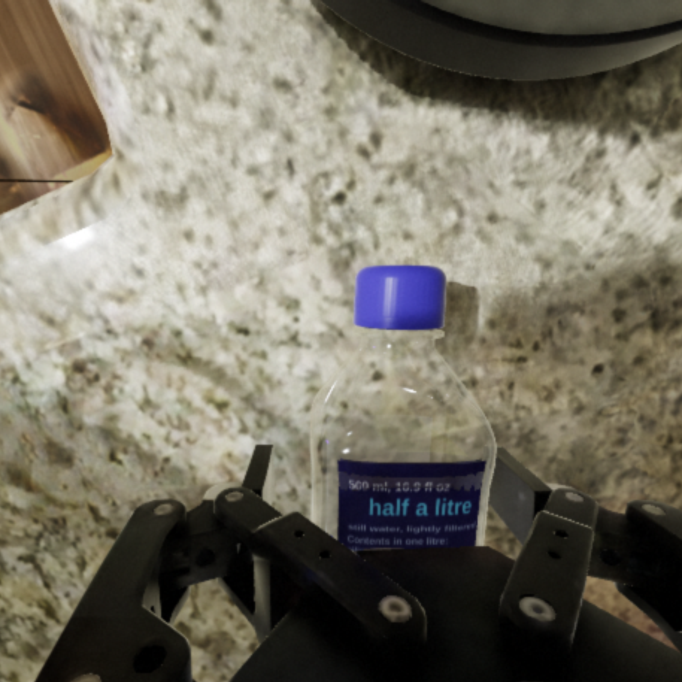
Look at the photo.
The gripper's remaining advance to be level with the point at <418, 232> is 0.005 metres.
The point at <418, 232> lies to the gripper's right.
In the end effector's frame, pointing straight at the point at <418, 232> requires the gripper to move up.
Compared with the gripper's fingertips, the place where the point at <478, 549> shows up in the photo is lower.
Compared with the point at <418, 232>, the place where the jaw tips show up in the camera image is lower.
